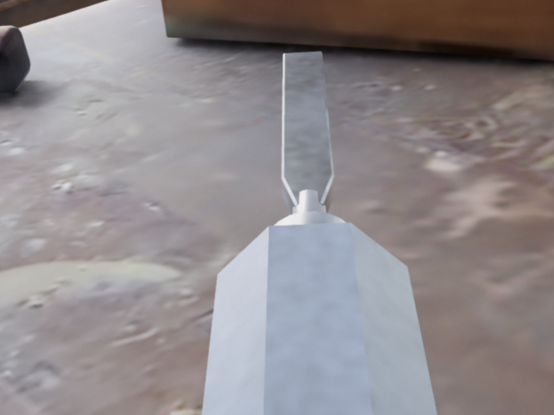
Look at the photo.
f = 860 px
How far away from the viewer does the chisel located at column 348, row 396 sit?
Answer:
9.7 centimeters
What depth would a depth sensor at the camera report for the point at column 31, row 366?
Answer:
22.7 centimeters
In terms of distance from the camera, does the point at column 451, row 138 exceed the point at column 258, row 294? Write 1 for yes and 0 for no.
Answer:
1
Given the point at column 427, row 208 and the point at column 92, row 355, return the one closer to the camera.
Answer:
the point at column 92, row 355
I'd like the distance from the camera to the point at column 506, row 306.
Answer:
23.5 centimeters
